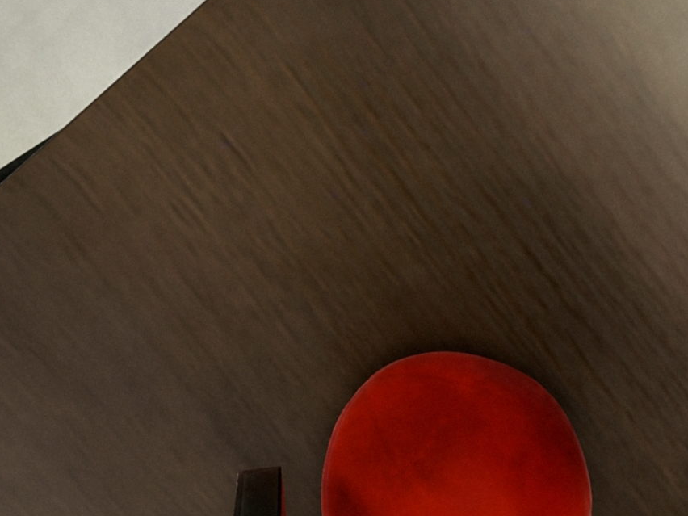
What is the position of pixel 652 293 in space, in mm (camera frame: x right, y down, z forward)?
(64, 7, 190)

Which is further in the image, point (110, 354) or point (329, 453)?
point (110, 354)

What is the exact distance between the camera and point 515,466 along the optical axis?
0.152m

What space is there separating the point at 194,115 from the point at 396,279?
0.052m

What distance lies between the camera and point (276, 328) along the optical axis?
7.60 inches

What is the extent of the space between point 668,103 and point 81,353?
0.427 feet

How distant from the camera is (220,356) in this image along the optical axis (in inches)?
7.67

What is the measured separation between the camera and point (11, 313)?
0.194 meters

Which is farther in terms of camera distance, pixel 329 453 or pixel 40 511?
pixel 40 511

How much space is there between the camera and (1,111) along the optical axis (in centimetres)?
89.4

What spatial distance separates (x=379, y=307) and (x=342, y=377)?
0.017 metres

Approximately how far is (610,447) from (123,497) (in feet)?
0.348

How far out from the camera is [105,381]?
197 millimetres

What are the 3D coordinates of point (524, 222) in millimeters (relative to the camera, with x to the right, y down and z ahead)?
(37, -7, 187)

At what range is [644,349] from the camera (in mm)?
193

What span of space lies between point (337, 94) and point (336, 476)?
0.073 m

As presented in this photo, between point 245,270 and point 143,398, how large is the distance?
0.036m

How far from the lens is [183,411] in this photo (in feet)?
0.649

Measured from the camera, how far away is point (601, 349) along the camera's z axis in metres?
0.193

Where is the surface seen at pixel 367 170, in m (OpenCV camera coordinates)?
(0.005, -0.018, 0.185)
